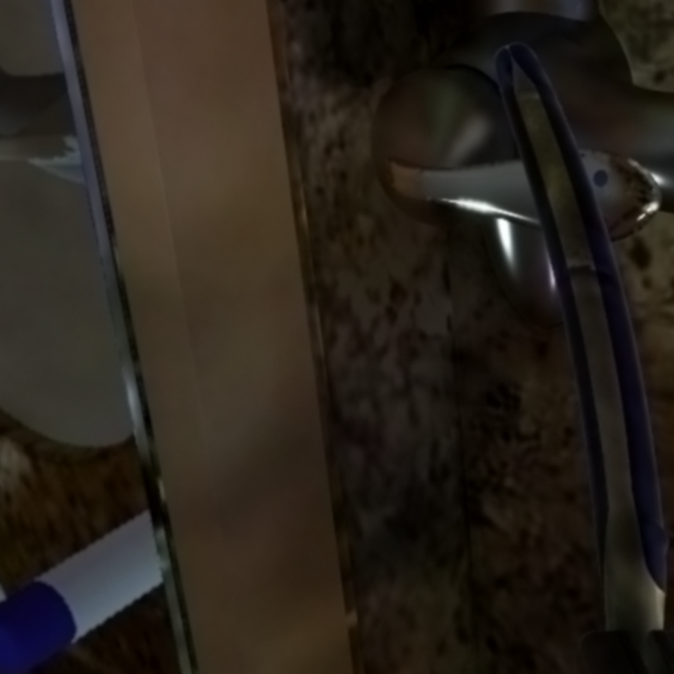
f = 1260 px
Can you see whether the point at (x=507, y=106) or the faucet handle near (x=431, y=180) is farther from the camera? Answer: The faucet handle near (x=431, y=180).
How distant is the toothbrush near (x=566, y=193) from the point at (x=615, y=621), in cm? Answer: 7.7 cm.
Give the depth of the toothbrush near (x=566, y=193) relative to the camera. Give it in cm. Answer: 21.2 cm.
